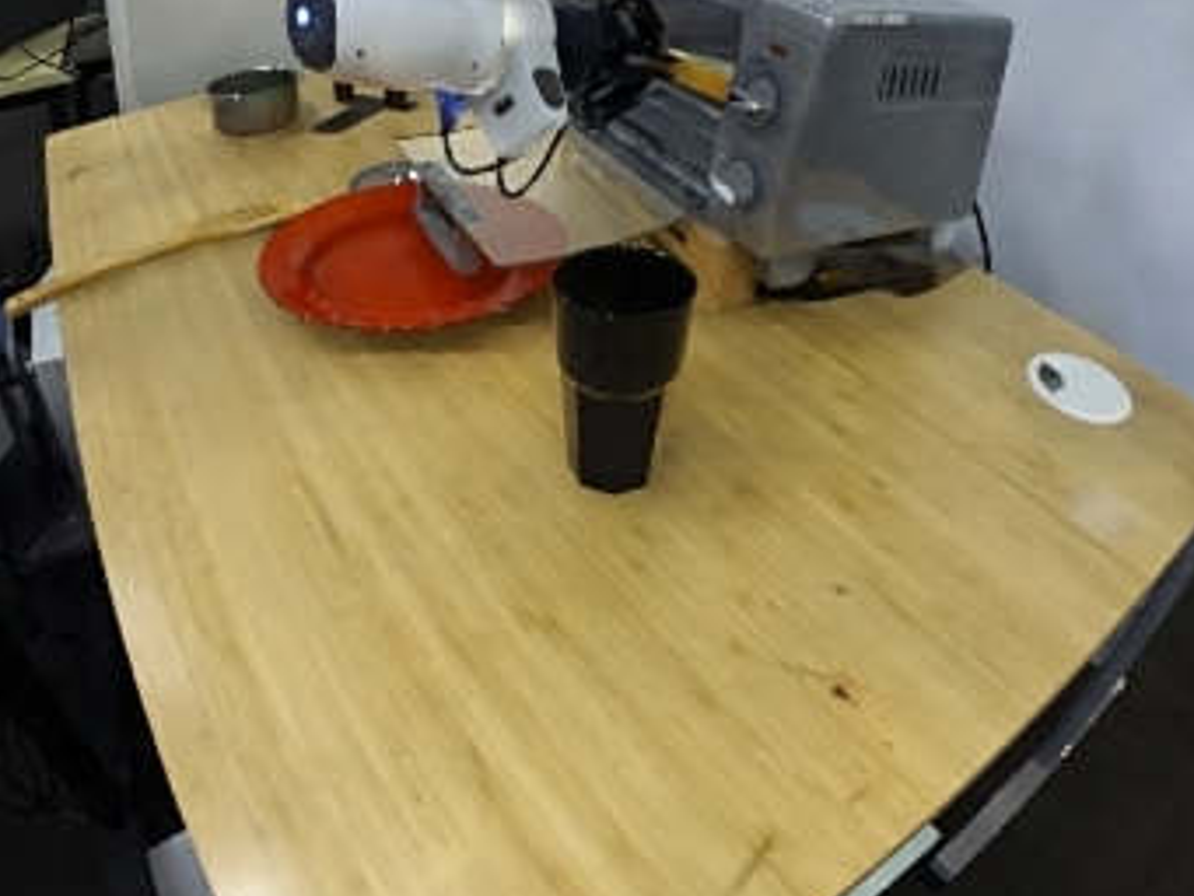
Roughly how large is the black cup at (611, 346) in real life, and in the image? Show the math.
Actual span ≈ 14.1 cm
Edges: (584, 486), (632, 245)
Span in pixels = sqrt((632 - 584)^2 + (486 - 245)^2) = 246 px
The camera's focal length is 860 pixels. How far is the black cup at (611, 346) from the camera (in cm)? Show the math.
Distance = focal length * actual span / span in pixels = 860 * 14.1 / 246 = 49.3 cm
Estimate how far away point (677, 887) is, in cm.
31.0
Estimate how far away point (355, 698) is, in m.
0.372
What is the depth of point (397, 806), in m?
0.329
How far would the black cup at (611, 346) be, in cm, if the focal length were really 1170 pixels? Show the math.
Distance = focal length * actual span / span in pixels = 1170 * 14.1 / 246 = 67.1 cm
